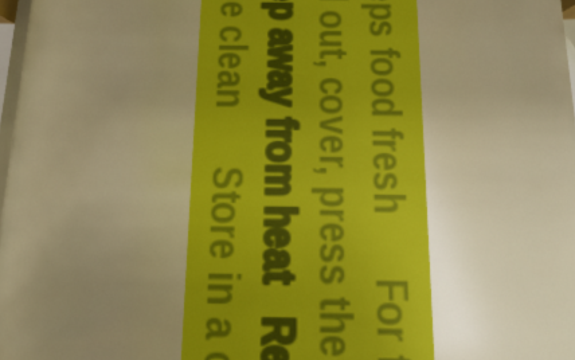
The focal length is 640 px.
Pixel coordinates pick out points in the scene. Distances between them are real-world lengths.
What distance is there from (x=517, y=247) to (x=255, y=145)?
0.033 m

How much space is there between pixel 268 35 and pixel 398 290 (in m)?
0.036

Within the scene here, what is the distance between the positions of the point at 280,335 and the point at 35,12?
52 mm

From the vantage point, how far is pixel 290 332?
0.071 m

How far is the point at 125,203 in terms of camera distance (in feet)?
0.247

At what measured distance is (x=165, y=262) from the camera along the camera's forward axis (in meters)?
0.073

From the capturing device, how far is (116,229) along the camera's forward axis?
74 mm

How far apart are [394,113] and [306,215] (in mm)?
17

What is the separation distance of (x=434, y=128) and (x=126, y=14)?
4.2 centimetres

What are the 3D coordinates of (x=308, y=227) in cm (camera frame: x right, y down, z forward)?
(0.2, 0.6, 7.4)

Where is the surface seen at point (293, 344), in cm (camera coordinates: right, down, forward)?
(0.1, 1.8, 7.1)

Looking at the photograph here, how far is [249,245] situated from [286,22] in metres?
0.029

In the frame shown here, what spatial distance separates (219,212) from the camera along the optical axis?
7.5cm

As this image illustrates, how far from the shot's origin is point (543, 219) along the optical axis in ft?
0.245

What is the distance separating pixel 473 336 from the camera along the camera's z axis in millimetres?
71

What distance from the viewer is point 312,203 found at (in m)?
0.075

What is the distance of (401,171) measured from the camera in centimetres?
7.6

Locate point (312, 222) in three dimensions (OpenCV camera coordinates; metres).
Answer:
(0.003, 0.005, 0.074)
